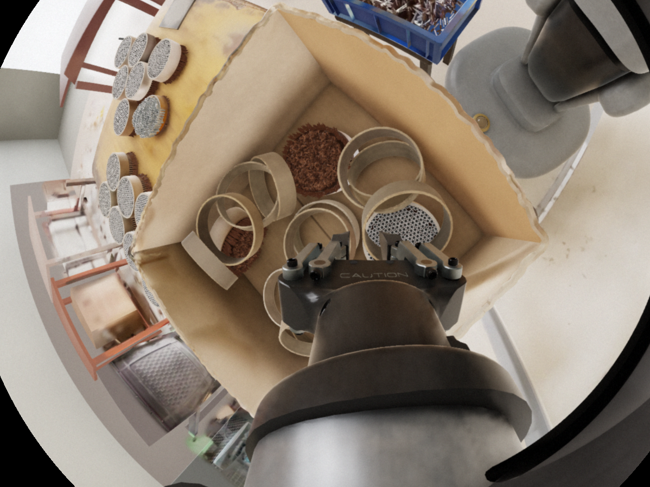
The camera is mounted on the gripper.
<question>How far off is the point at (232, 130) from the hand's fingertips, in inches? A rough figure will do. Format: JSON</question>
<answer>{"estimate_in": 7}</answer>
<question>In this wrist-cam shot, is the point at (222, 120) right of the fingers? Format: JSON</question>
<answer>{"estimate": false}</answer>
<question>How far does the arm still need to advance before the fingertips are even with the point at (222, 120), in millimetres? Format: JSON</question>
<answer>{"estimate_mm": 25}</answer>
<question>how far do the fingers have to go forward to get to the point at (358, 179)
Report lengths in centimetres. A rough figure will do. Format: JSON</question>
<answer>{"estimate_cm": 12}</answer>
